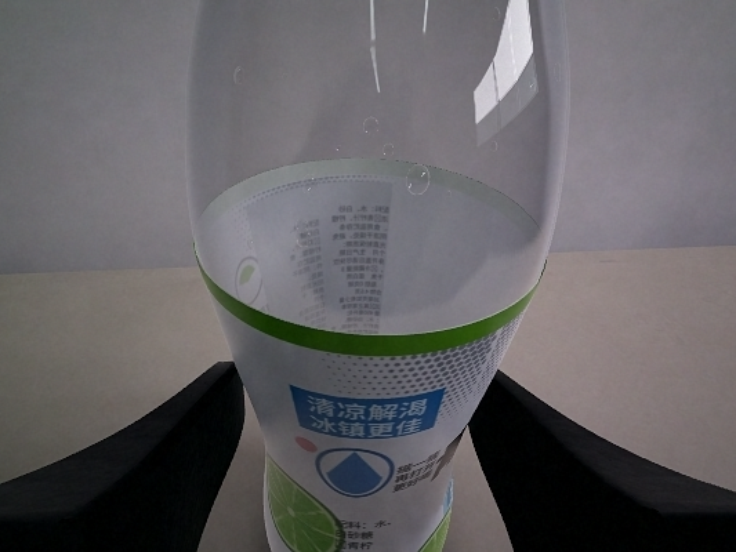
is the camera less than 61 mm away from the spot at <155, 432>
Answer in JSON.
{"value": false}
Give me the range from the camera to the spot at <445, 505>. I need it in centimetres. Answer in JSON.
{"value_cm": 12.1}
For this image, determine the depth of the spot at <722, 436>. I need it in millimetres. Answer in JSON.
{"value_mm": 199}
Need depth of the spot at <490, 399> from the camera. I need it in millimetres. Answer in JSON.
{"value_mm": 108}
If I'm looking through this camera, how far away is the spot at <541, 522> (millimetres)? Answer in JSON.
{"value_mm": 82}
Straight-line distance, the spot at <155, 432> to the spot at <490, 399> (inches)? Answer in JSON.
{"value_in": 3.2}
